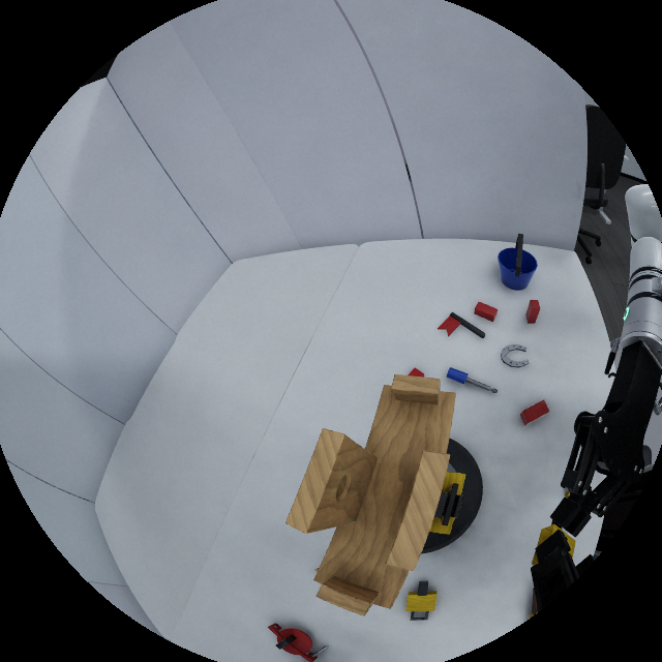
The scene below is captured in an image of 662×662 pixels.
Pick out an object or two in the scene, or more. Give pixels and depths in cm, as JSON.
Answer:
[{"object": "flag", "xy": [452, 319], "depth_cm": 38.6}, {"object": "post", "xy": [378, 493], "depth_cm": 8.2}, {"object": "pail", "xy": [518, 270], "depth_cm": 32.3}]

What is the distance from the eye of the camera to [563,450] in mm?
187

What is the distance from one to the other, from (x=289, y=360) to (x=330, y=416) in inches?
6.34

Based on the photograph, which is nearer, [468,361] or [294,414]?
[468,361]

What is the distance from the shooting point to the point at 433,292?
1.466 ft

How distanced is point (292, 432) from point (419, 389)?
0.338m

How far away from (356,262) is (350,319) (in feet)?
0.642

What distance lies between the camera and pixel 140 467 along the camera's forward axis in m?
0.444

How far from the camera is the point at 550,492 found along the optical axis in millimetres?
164

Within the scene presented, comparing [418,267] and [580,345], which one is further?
[418,267]

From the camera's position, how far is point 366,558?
6.5 cm

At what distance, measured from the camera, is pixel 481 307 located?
14.26 inches

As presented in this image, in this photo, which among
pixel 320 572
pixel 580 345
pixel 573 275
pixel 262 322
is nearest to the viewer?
pixel 320 572

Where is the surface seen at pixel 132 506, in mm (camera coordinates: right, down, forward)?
(-534, 473, 366)

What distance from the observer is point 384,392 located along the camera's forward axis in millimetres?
110

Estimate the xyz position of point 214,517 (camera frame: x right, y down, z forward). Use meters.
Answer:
(-0.213, 0.342, 0.312)

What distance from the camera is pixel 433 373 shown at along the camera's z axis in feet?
1.141

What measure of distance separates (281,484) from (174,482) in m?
0.297
